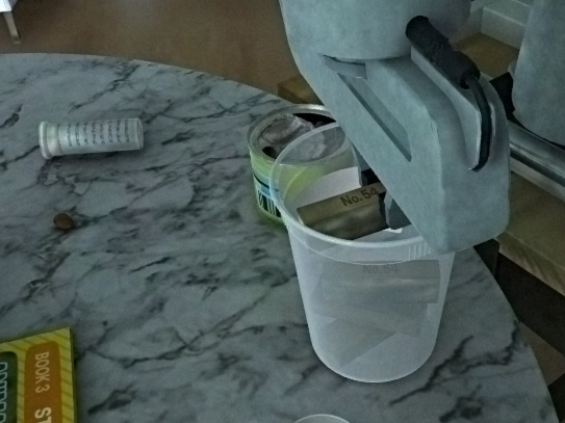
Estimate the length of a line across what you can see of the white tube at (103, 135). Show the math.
Real size ≈ 7.4 cm
Opposite edges: (59, 139), (143, 133)
Size in pixels = √((143 - 59)² + (139 - 133)²) = 84 px
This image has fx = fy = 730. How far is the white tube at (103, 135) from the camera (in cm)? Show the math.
Distance from the camera = focal length · real size / size in pixels = 730 · 7.4 / 84 = 64.3 cm
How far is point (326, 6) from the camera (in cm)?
30.7
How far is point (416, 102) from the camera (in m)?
0.295
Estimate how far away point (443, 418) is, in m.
0.448
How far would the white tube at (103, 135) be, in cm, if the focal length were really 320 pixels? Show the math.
Distance from the camera = focal length · real size / size in pixels = 320 · 7.4 / 84 = 28.2 cm
